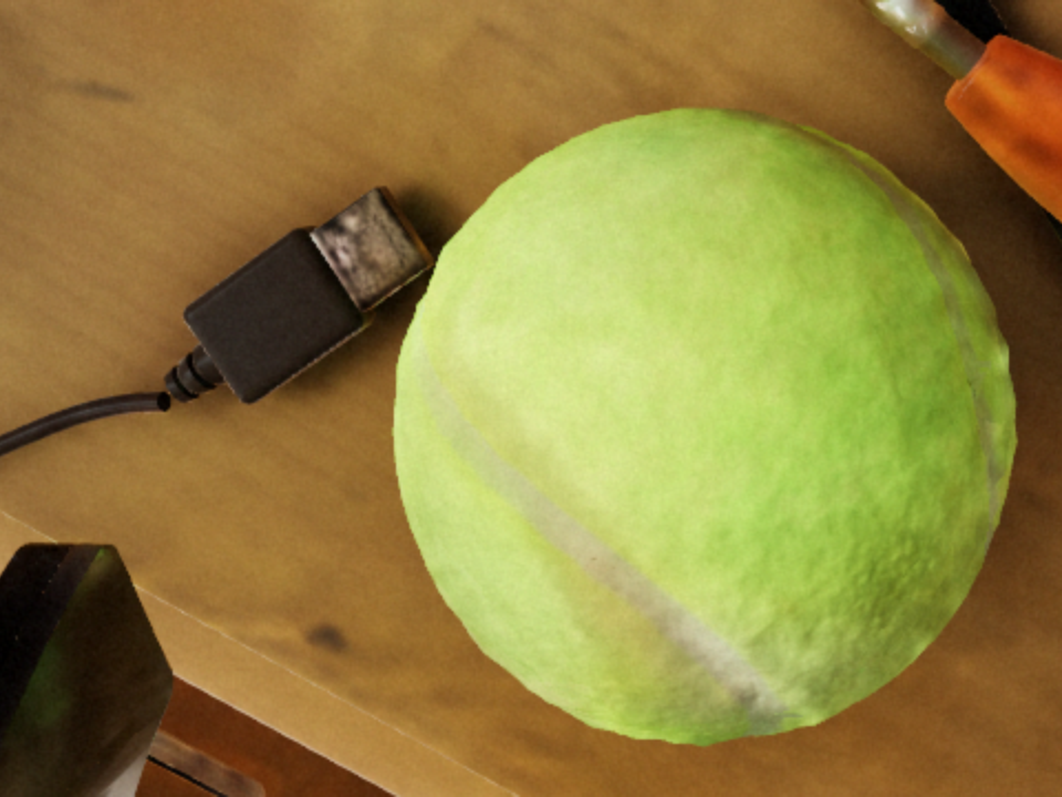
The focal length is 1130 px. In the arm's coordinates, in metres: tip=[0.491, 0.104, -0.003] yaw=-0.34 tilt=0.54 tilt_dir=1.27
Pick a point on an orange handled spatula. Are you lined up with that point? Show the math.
Orange handled spatula: pixel (1060, 149)
Spot straight below the gripper: (644, 406)
Error right in the image ≈ 0.047 m
Error up in the image ≈ 0.033 m
Image right, in the arm's axes = (cos(yaw), sin(yaw)) = (cos(-0.34), sin(-0.34)) = (0.943, -0.333)
Image up, in the arm's axes = (-sin(yaw), cos(yaw)) = (0.333, 0.943)
Move = error right * image right + error up * image up = 0.047 * (0.943, -0.333) + 0.033 * (0.333, 0.943) = (0.055, 0.015) m
Target = tip + move = (0.491, 0.104) + (0.055, 0.015) = (0.546, 0.119) m
Distance to move = sqrt(0.055^2 + 0.015^2) = 0.057 m
Lined up (within 0.02 m)? 0.057 >= 0.02, so no
